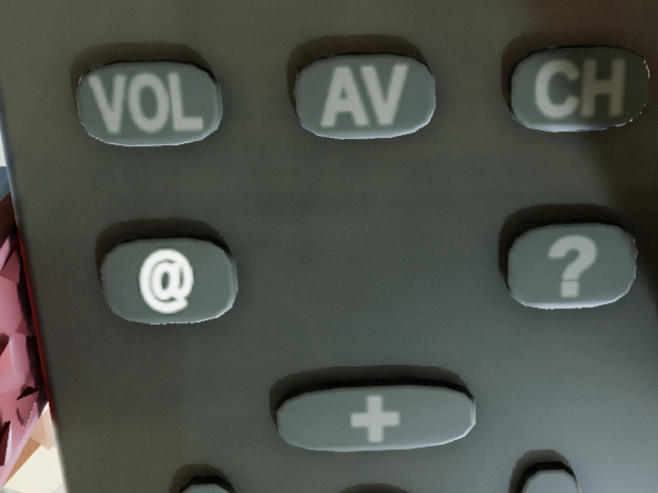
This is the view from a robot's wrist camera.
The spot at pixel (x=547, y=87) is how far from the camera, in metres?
0.053 m
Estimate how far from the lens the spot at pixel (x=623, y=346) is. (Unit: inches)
2.3 in
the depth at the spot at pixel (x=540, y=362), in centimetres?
6.0 cm
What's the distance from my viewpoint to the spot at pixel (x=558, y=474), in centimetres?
6.1 cm
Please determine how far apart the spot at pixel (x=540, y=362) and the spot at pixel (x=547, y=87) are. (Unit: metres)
0.021 m
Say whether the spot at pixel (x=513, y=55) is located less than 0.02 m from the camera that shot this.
No
